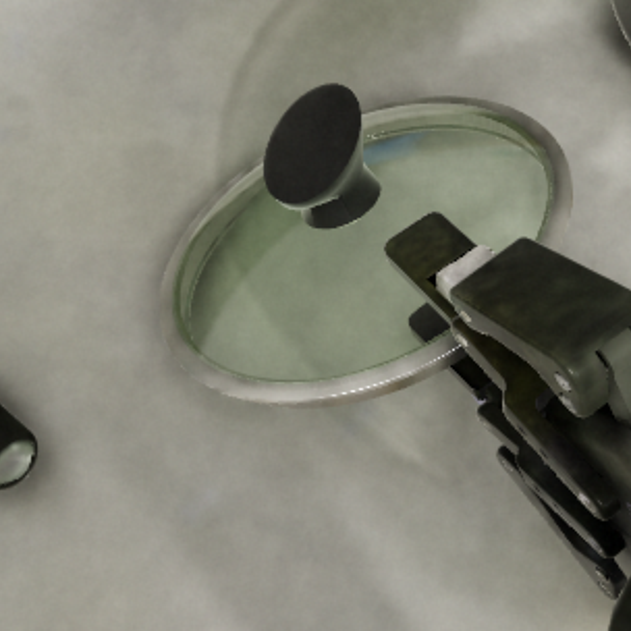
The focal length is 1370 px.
Input: What is the distance between the camera and the surface at (306, 81)?
Output: Close to 547 millimetres.
Input: What's the depth of the surface at (549, 3) in this frame?
Output: About 555 millimetres.
Input: Say how much deeper the surface at (279, 501) sits than the surface at (567, 513).
Output: The surface at (279, 501) is 106 millimetres farther back.
